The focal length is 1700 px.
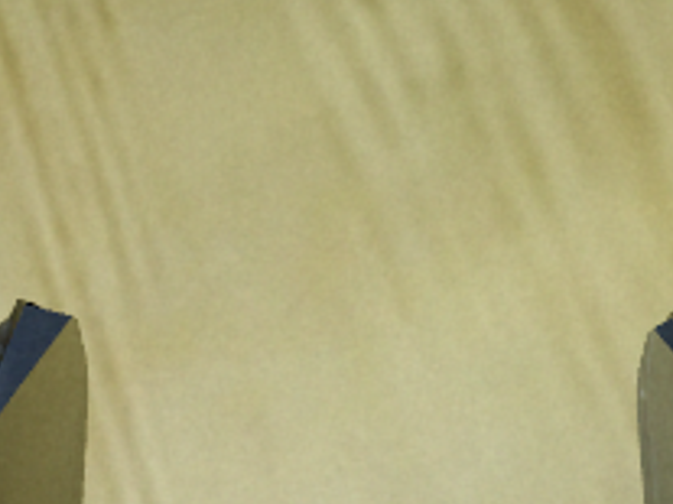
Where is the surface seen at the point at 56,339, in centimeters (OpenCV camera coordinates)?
(-2.2, 0.7, 13.6)

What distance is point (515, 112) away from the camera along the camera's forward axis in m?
0.270

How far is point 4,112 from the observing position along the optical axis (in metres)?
0.315

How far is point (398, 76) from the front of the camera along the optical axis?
0.281 meters

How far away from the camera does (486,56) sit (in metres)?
0.275

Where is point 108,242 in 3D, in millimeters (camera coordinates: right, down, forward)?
(-40, -2, 299)

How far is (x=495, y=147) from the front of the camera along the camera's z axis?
27.0cm

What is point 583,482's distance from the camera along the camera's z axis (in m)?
0.251

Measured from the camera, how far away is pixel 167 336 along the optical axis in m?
0.289

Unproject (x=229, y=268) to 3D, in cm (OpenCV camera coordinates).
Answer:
(-1.8, 0.3, 28.7)

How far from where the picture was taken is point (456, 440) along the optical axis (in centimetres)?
26.2

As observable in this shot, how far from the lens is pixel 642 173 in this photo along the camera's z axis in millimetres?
259
